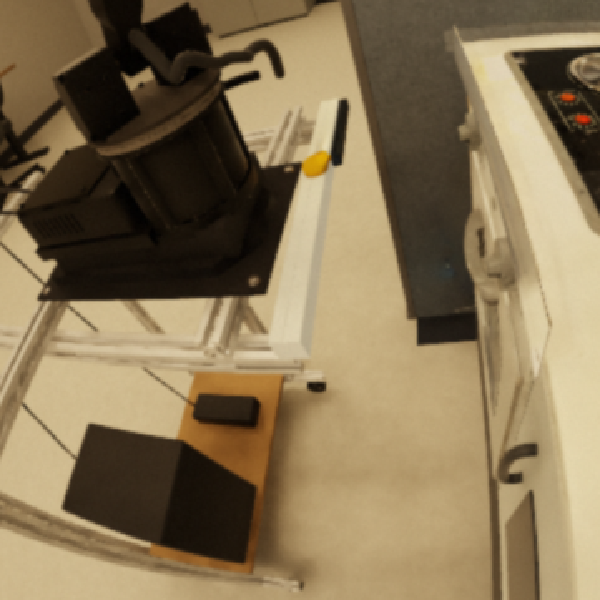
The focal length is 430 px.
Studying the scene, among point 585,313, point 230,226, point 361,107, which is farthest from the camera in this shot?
point 361,107

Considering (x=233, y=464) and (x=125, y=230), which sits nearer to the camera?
(x=125, y=230)

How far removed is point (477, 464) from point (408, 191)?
1.783ft

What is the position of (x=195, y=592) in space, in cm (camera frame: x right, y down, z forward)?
(-23.8, 62.0, 75.6)

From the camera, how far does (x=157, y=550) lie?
2.463 ft

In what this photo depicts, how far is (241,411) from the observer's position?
33.80 inches

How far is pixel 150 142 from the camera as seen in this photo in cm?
22.1

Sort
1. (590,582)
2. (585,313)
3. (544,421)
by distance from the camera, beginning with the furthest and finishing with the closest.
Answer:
(544,421), (585,313), (590,582)

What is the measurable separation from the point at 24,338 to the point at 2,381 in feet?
0.147

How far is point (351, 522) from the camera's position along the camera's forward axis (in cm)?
76.8

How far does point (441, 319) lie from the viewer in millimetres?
973

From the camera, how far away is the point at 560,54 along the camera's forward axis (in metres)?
0.319

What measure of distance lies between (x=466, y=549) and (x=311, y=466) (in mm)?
353

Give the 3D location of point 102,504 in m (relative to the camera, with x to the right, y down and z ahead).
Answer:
(-0.300, 0.313, 0.558)

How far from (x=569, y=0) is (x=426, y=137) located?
32.6 cm

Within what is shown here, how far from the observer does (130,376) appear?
1.174 m

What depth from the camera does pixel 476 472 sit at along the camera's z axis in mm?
743

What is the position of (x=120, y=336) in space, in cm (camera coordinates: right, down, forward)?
(-14.2, 3.3, 32.2)

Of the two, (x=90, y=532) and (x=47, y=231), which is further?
(x=90, y=532)

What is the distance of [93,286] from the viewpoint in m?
0.334

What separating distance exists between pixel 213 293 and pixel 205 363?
0.048m

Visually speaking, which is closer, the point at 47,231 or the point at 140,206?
the point at 140,206

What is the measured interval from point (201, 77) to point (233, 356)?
17.8 cm
